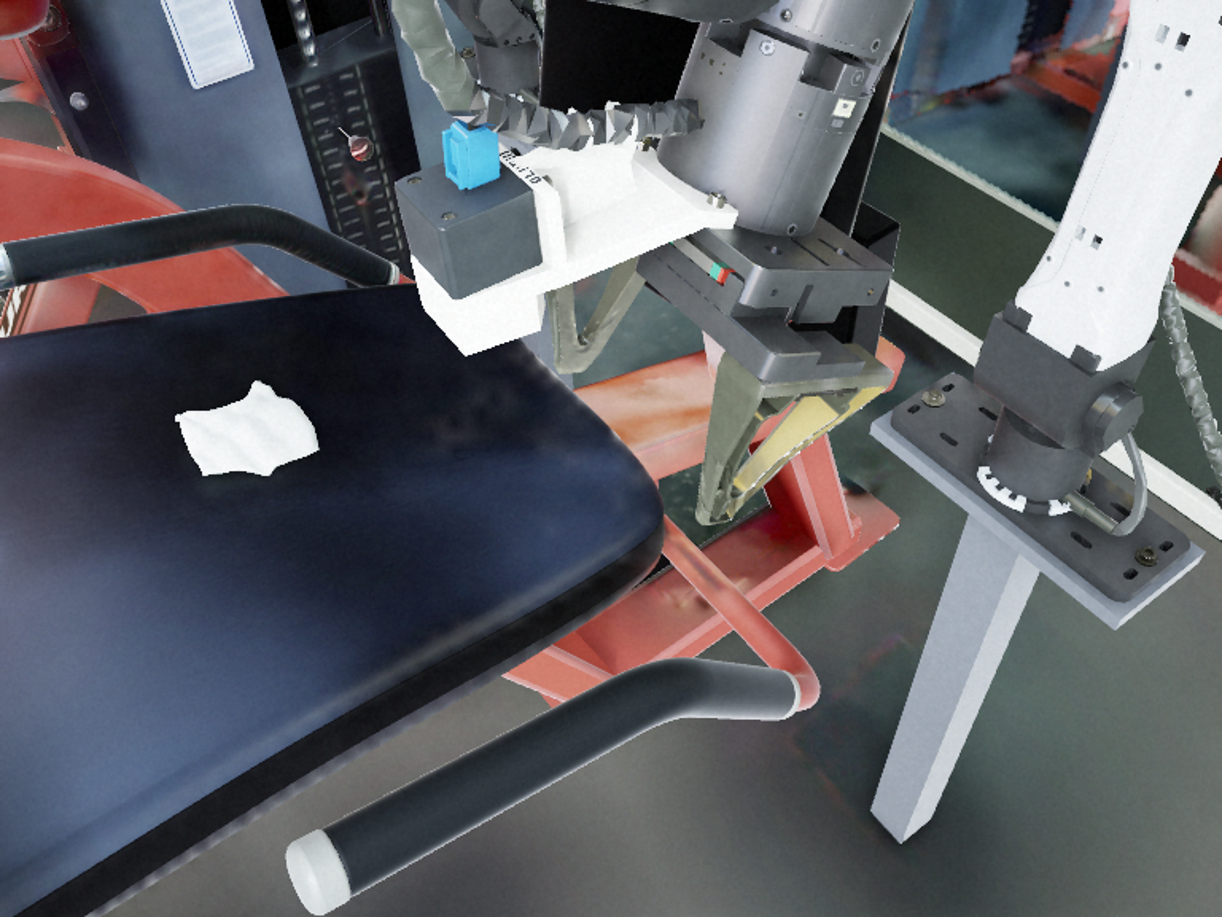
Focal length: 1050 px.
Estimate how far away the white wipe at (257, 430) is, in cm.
72.6
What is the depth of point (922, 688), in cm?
91.3
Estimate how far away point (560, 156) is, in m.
0.29
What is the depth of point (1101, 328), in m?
0.55
